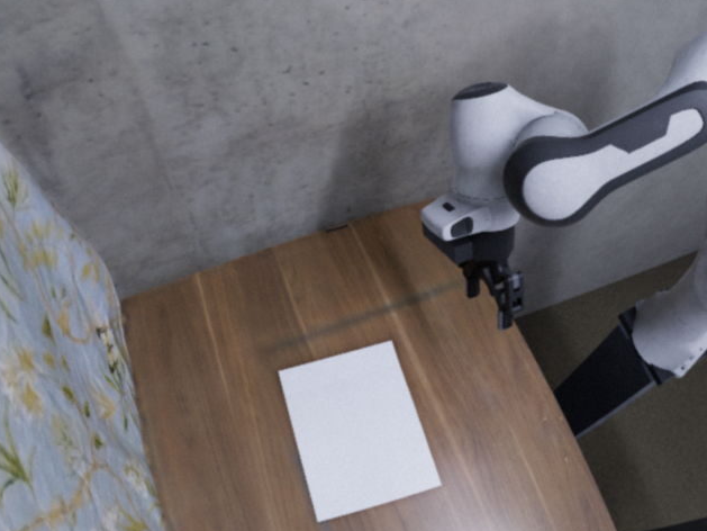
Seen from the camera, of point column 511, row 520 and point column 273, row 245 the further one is point column 273, row 245.
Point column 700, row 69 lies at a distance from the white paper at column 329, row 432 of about 0.760 metres.
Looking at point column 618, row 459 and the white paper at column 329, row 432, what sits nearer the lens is the white paper at column 329, row 432.
